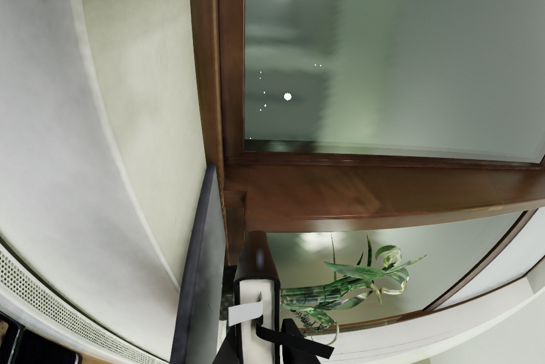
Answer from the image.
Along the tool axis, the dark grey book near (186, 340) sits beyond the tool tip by 14 millimetres.
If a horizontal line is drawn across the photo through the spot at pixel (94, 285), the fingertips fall below it.
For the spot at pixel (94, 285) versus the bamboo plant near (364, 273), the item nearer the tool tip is the spot at pixel (94, 285).
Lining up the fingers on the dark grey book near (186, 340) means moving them 44 millimetres left and 51 millimetres down.
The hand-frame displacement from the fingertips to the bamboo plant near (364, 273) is 168 millimetres right, 174 millimetres down and 172 millimetres forward.
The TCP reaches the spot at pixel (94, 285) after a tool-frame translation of 147 millimetres left, 72 millimetres down and 64 millimetres forward.
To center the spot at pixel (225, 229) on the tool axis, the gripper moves 36 millimetres left and 116 millimetres down.
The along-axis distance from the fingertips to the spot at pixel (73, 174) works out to 26 millimetres.
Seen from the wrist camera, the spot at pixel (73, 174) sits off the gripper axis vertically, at 63 millimetres up.
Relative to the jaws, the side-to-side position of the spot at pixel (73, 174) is 85 millimetres left.
